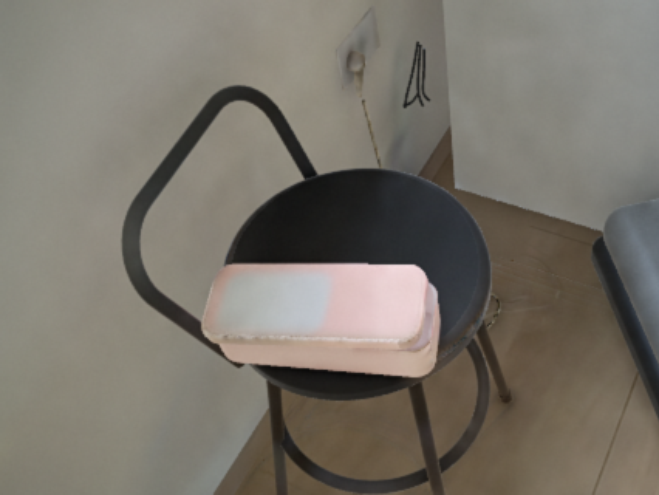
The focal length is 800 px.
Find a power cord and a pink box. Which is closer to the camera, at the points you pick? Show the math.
Power cord: at (356, 61), depth ≈ 114.7 cm
Pink box: at (373, 319), depth ≈ 70.8 cm
Depths: 70.8 < 114.7
Answer: pink box
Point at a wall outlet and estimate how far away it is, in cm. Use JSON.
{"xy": [367, 36], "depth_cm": 118.7}
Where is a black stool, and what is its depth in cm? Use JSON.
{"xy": [372, 201], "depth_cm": 90.0}
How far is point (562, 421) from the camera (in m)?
1.25
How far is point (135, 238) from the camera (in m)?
0.74
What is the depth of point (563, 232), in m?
1.49
